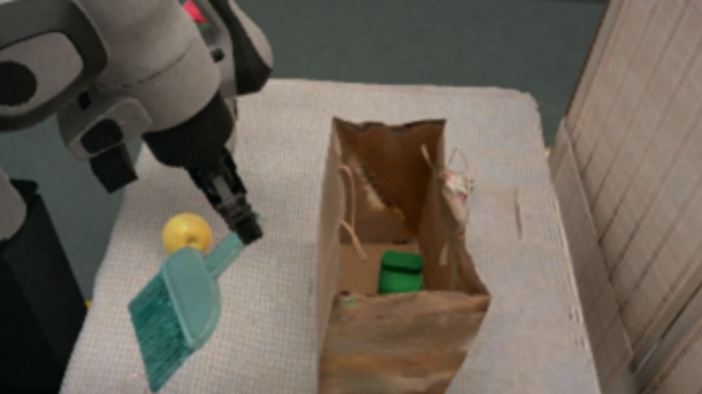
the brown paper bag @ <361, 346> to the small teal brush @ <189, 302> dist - 224mm
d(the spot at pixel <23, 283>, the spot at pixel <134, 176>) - 718mm
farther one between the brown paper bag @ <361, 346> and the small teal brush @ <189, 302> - The brown paper bag
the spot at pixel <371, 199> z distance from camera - 1050mm
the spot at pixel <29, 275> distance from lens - 1152mm
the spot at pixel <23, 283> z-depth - 1133mm
